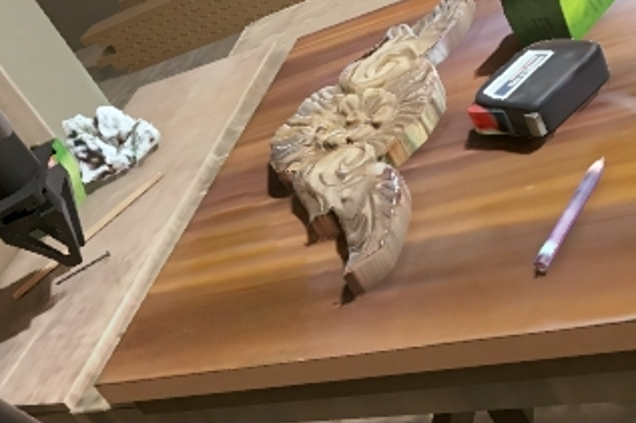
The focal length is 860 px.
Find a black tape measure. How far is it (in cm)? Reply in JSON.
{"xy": [538, 91], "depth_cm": 58.2}
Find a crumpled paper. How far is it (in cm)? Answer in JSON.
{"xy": [115, 143], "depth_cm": 100.3}
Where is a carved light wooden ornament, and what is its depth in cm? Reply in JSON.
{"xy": [336, 123], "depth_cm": 74.0}
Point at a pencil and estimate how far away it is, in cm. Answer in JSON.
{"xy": [548, 253], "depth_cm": 48.2}
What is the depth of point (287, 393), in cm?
57.1
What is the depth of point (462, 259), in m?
0.528
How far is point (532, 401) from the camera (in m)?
0.512
